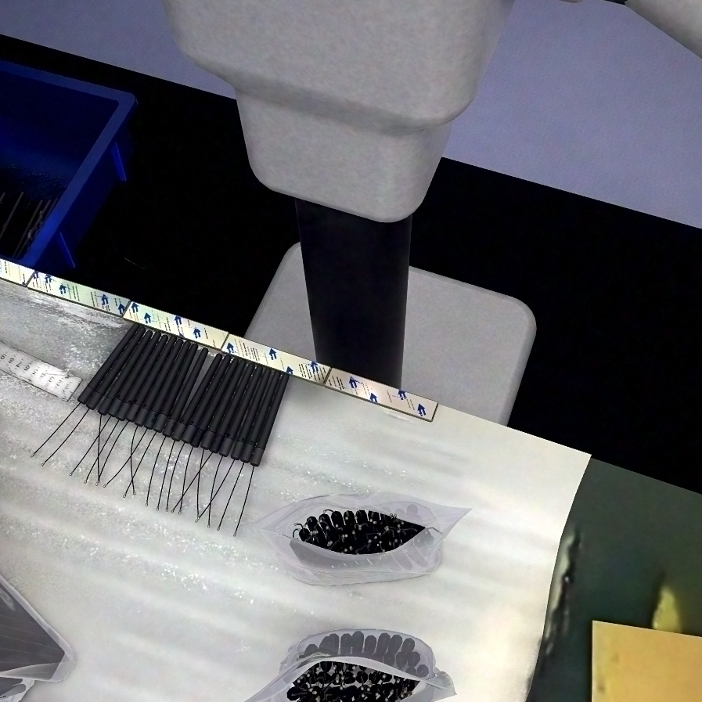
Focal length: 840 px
> How far from the camera would you say the black rod at pixel (165, 409) is? In millimetres, please. Digits only.
836
> Distance from camera: which is greater, the surface at (606, 214) or the filled bag at pixel (415, 530)?
surface at (606, 214)
> Can you see whether the surface at (10, 228) or the surface at (493, 217) is farther from the camera?
surface at (493, 217)
> Which has the lower depth value, the surface at (147, 268) or the surface at (365, 379)?
surface at (365, 379)
> At what distance from the camera does the surface at (505, 106) appear? In millimetres, please. Digits only.
2036
